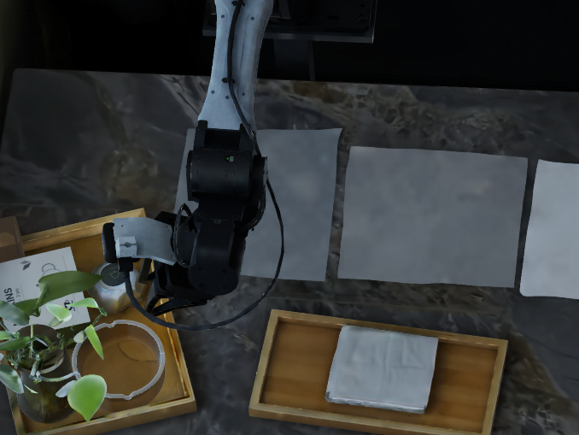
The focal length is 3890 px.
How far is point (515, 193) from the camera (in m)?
4.642
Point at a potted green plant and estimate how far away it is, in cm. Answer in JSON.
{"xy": [43, 396], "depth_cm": 449.9}
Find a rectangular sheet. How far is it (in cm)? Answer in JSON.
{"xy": [424, 239], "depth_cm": 462.1}
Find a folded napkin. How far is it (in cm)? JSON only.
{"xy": [377, 380], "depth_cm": 449.5}
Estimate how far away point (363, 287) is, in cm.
459.8
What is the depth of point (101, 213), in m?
4.696
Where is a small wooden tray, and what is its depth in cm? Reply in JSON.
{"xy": [306, 375], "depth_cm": 452.8}
